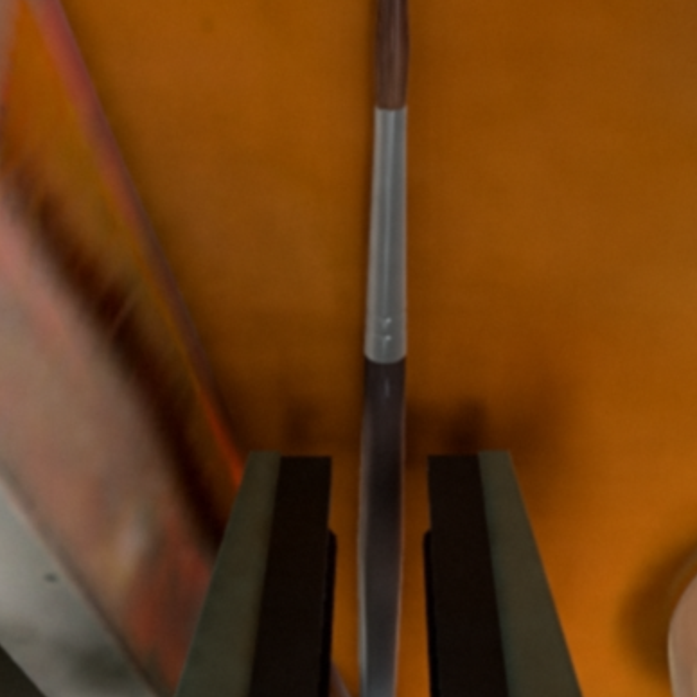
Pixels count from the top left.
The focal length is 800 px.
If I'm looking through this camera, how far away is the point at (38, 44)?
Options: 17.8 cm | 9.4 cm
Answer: 9.4 cm
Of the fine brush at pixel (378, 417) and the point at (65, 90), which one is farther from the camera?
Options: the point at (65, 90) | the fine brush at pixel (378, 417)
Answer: the fine brush at pixel (378, 417)
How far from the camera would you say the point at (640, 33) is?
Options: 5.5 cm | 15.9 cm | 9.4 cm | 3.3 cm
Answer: 9.4 cm
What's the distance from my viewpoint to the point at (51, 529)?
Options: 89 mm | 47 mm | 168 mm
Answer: 89 mm
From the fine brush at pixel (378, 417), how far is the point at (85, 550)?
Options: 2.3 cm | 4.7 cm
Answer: 4.7 cm
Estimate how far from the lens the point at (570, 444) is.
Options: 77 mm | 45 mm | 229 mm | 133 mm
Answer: 133 mm
